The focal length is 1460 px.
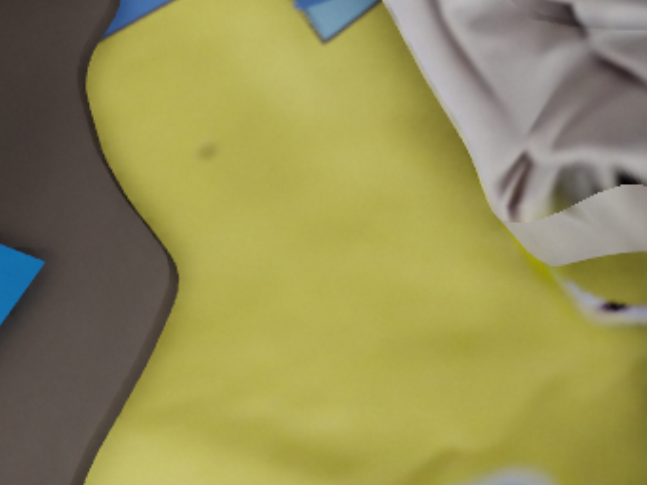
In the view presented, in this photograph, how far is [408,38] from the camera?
34.0 centimetres

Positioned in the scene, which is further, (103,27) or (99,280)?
(103,27)

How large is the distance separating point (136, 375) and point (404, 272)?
0.064 metres

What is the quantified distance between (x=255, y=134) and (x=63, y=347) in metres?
0.071

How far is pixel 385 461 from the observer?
0.997 ft

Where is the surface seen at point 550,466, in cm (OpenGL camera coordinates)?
(4.5, -4.5, -29.4)

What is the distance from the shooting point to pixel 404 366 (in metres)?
0.315

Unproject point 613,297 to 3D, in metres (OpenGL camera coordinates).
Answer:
(0.060, -0.012, -0.308)

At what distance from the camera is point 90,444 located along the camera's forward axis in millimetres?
316

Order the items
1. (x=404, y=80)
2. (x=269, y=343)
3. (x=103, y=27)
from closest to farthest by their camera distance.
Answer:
1. (x=269, y=343)
2. (x=404, y=80)
3. (x=103, y=27)

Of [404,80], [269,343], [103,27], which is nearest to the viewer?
[269,343]

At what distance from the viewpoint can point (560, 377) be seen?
0.995 feet

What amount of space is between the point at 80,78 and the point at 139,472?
114 mm

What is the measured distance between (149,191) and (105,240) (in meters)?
0.019

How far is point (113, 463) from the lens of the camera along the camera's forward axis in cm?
31.5

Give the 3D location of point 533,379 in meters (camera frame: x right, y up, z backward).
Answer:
(0.043, -0.028, -0.305)

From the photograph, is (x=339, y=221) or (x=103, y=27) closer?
(x=339, y=221)

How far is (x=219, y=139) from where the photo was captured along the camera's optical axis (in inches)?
14.06

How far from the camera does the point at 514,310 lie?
31.4cm

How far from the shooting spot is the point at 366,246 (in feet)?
1.084

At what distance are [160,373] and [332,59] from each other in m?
0.091

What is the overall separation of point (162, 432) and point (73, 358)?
0.028m
